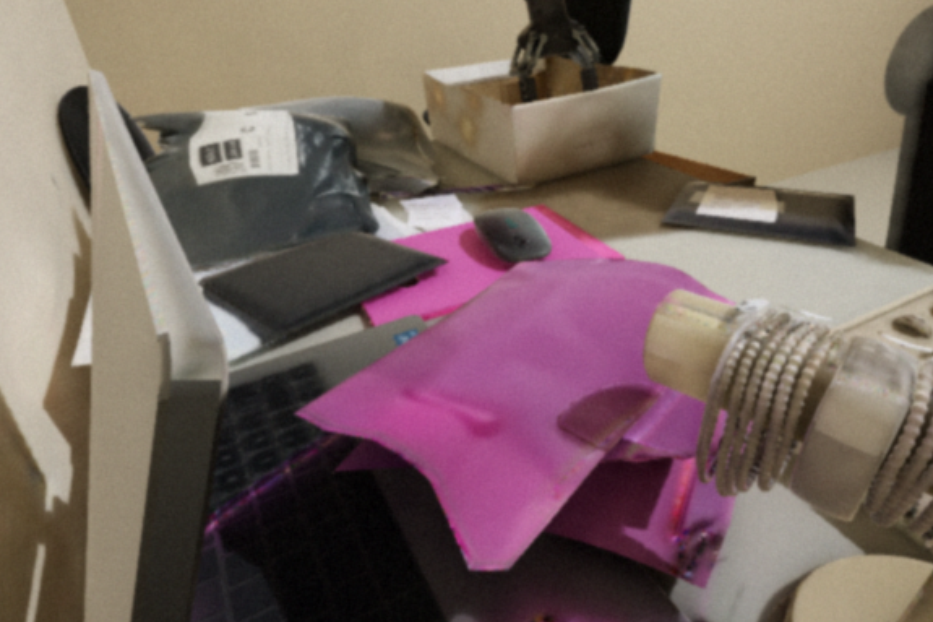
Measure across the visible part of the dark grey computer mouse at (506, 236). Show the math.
Physical size ~ 5.7 cm
Edge pixels: (482, 240), (543, 230)
Apparent size = sqrt((543 - 482)**2 + (240 - 230)**2) = 62 px
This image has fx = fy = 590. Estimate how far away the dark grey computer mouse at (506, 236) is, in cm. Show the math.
Depth = focal length * physical size / apparent size = 590 * 5.7 / 62 = 54.2 cm
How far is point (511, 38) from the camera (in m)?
1.868
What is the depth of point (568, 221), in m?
0.610
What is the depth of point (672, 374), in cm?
22.0
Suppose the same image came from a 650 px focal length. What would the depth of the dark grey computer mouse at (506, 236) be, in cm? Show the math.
Depth = focal length * physical size / apparent size = 650 * 5.7 / 62 = 59.8 cm
